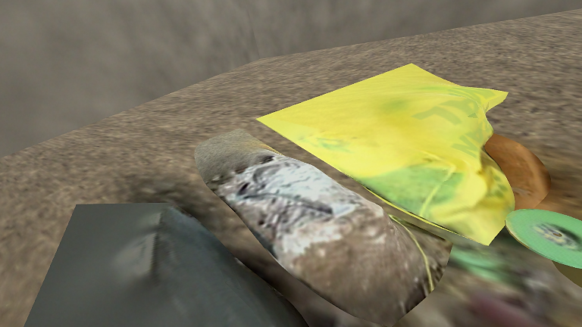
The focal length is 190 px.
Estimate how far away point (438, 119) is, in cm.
40.7
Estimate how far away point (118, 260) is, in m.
0.33
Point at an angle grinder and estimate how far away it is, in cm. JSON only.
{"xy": [542, 222], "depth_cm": 27.5}
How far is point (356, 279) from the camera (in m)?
0.26
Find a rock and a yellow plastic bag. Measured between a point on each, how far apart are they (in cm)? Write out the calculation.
Rock: pixel (384, 288), depth ≈ 25.7 cm
Yellow plastic bag: pixel (380, 143), depth ≈ 41.7 cm
Gap across the image ≈ 22.4 cm
Depth gap = 41.7 - 25.7 = 16.0 cm
Distance = √(gap across the image² + depth gap²) = √(22.4² + 16.0²) = 27.5 cm
